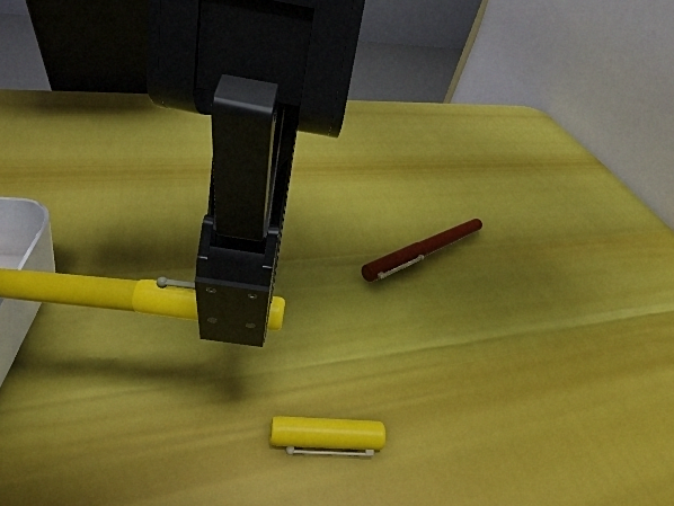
What's the camera's distance to the dark red fountain pen seen at (440, 243)?
(A) 7.9in (B) 4.5in (C) 14.0in
Answer: C
is the spot at pixel (579, 28) closer than 12in to the camera
(A) No (B) Yes
Answer: A
Estimate depth: the yellow fountain pen seen at (120, 295).
(A) 3.3in (B) 6.6in (C) 0.8in (D) 1.7in
Answer: B
depth of the spot at pixel (27, 291)
(A) 3.0in (B) 13.8in (C) 6.4in (D) 29.7in
Answer: C
Say which is nearer to the lens: the spot at pixel (573, 106) or the spot at pixel (70, 276).
(A) the spot at pixel (573, 106) (B) the spot at pixel (70, 276)
Answer: B
what's the gap in depth from the spot at pixel (116, 26) to the spot at pixel (591, 16)
(A) 2.1in (B) 4.2in (C) 8.5in (D) 1.1in
Answer: B
